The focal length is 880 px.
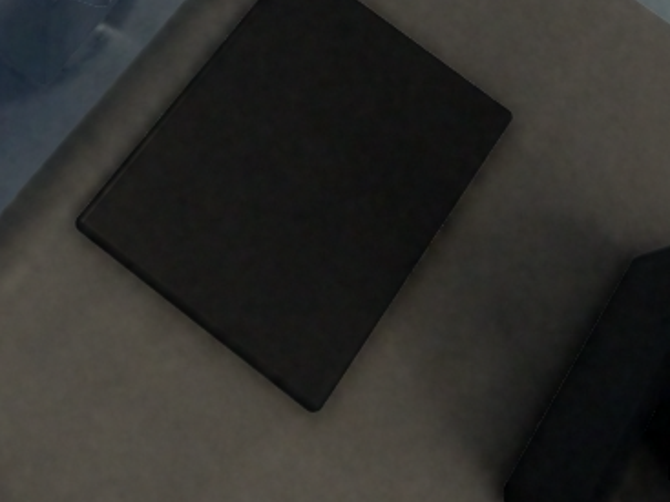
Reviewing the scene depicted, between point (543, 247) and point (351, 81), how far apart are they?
0.133 meters

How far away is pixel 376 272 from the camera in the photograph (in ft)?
1.502

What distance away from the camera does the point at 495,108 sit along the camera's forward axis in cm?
50.0

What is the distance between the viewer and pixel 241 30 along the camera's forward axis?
46.3 cm

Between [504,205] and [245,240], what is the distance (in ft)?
0.476

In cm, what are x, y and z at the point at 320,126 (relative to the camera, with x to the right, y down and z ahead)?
(-0.9, -6.6, 46.5)

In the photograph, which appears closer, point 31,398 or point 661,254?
point 31,398

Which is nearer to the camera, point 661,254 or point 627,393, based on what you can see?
point 627,393

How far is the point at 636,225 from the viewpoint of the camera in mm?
520

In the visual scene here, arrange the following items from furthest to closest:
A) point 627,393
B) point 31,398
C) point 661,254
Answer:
point 661,254 > point 627,393 > point 31,398

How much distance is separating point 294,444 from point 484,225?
154 mm

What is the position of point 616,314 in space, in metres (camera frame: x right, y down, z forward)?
(0.134, 0.029, 0.481)

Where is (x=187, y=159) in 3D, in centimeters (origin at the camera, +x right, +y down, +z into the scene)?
(-7.5, -4.6, 43.8)

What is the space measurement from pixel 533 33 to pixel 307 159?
162 millimetres

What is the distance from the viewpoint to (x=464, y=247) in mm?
484

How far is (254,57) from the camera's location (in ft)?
1.514

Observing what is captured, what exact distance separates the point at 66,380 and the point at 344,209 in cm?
16.3

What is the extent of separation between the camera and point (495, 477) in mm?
463

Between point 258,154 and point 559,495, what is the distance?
0.667ft

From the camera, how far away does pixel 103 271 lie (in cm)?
41.9

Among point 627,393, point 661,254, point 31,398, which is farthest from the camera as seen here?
point 661,254

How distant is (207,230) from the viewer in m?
0.434

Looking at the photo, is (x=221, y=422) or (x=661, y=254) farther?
(x=661, y=254)
